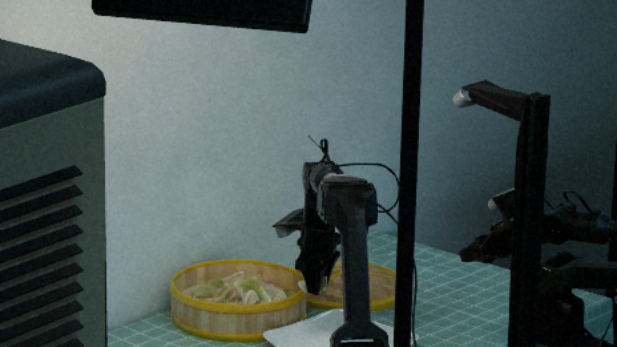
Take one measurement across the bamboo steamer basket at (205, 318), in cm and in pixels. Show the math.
True size ≈ 25.1 cm
Opposite edges: (171, 301), (305, 301)
Size in the image = 305 - 171 = 134 px
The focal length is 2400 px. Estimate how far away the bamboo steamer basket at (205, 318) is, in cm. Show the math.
Depth = focal length * true size / size in the image = 2400 * 25.1 / 134 = 449.6 cm
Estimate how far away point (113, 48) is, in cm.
432.2
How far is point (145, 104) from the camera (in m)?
4.43
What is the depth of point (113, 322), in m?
4.51
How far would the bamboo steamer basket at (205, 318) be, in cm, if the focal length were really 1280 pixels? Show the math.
Depth = focal length * true size / size in the image = 1280 * 25.1 / 134 = 239.8 cm
